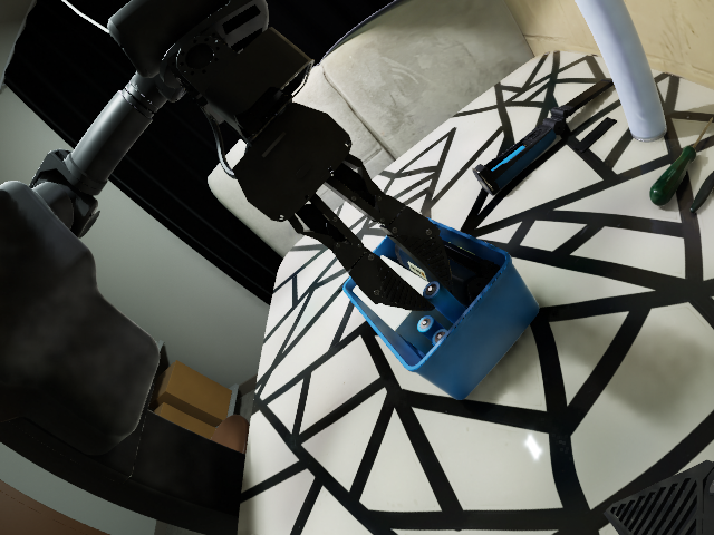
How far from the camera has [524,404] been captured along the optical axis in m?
0.261

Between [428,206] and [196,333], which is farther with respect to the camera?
[196,333]

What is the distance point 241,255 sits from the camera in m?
1.399

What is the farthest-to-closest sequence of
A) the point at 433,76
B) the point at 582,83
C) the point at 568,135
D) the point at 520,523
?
the point at 433,76 > the point at 582,83 > the point at 568,135 > the point at 520,523

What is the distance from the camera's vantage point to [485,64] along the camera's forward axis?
0.732 m

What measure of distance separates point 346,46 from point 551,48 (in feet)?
1.647

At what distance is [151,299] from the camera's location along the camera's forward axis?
1570 mm

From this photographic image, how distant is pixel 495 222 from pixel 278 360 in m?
0.438

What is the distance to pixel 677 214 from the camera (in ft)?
0.762

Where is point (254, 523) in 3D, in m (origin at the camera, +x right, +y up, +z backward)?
(-0.143, -0.360, -0.377)

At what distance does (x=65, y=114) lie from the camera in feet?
3.031

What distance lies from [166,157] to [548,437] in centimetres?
135.3

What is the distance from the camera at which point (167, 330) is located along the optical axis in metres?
1.714

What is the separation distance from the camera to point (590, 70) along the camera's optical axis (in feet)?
1.474

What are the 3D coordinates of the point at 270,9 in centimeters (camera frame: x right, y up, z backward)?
(-26.3, 78.5, -82.1)

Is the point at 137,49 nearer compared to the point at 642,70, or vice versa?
the point at 137,49

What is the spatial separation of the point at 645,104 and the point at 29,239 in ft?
2.451
